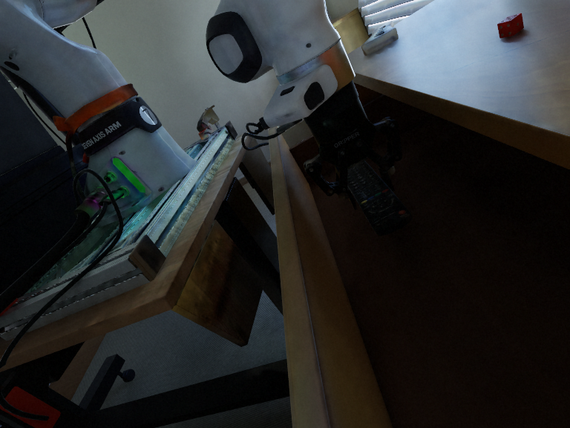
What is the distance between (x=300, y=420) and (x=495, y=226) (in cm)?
37.6

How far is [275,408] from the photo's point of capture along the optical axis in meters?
0.976

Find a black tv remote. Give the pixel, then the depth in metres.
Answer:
(390, 208), 0.411 metres

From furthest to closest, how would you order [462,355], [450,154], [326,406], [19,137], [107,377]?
[107,377] → [19,137] → [450,154] → [462,355] → [326,406]

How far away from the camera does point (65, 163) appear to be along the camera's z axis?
0.642 metres

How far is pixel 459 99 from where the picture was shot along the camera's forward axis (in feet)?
0.831

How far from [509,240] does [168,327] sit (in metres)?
1.653

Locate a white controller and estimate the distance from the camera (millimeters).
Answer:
[387, 29], 564 millimeters

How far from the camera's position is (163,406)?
103.8 centimetres

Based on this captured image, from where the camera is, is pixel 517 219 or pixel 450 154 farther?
pixel 450 154

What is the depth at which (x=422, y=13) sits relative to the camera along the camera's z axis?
623mm

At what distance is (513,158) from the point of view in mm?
491

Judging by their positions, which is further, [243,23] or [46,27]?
[46,27]

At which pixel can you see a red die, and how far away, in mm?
[508,27], 297 mm

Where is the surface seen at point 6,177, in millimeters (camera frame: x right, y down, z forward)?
(-542, -70, 605)

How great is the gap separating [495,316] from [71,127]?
2.040ft

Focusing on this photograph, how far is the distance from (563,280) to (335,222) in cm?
34.9

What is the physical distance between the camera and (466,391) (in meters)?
0.286

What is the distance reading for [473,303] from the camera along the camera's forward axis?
1.135 feet

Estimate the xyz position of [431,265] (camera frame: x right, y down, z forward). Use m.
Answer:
(0.195, 0.069, 0.414)
